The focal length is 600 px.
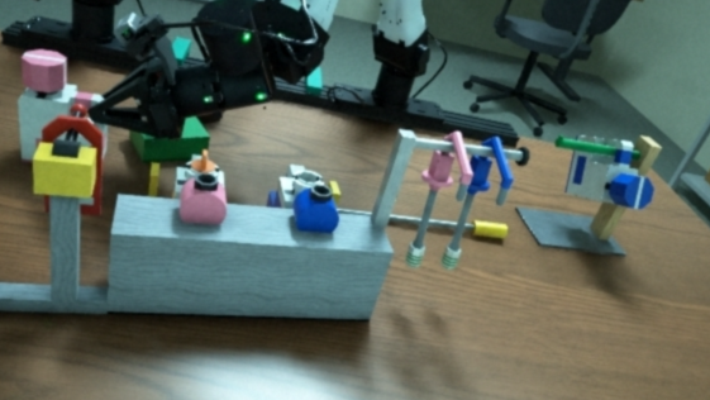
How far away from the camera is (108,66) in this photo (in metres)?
0.964

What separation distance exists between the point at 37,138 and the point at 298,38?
0.317 meters

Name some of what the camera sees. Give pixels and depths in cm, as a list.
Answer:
- grey stand [251,247]: 52.9 cm
- metal rod [489,232]: 80.3 cm
- pink cap [46,77]: 64.5 cm

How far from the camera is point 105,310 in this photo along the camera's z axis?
1.751 ft

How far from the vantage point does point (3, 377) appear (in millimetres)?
459

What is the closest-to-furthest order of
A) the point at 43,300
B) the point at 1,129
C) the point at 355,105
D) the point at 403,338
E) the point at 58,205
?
1. the point at 58,205
2. the point at 43,300
3. the point at 403,338
4. the point at 1,129
5. the point at 355,105

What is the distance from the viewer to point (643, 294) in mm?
792

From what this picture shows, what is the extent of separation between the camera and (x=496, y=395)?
1.883ft

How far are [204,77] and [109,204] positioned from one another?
17.6 centimetres

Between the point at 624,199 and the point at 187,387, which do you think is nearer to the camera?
the point at 187,387

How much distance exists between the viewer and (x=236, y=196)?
0.744 metres

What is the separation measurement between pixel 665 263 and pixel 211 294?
66.6 centimetres

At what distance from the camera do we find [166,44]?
67.2 cm

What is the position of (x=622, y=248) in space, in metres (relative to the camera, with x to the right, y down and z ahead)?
(0.384, 0.070, 0.871)

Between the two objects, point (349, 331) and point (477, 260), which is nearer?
point (349, 331)

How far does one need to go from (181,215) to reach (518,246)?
47.4cm

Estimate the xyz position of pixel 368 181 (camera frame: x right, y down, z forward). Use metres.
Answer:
(0.020, -0.026, 0.861)

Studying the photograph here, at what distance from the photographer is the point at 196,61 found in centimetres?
101.7
